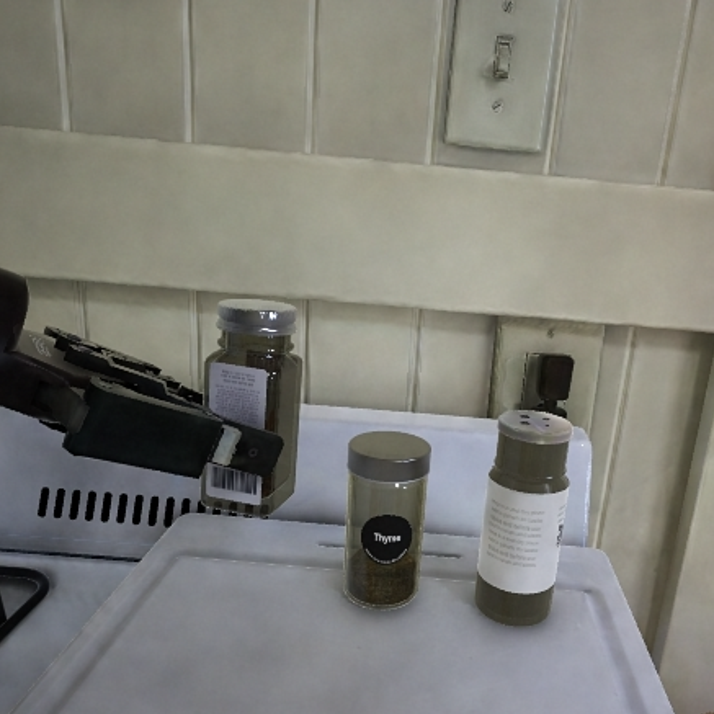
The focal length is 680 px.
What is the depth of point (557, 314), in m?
0.494
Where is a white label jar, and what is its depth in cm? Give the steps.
Position in the image: (518, 590)
Opposite edges: (507, 625), (538, 412)
Span in the image = sqrt((538 - 507)**2 + (625 - 412)**2) = 215 px
Physical span ~ 11.6 cm
Depth = focal length * physical span / span in the image = 680 * 11.6 / 215 = 36.7 cm
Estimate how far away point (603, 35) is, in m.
0.456
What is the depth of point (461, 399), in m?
0.532
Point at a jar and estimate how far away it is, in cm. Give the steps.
Position in the image: (388, 464)
Opposite edges: (384, 609), (389, 431)
Span in the image = sqrt((389 - 384)**2 + (609 - 431)**2) = 178 px
Physical span ~ 9.6 cm
Depth = focal length * physical span / span in the image = 680 * 9.6 / 178 = 36.7 cm
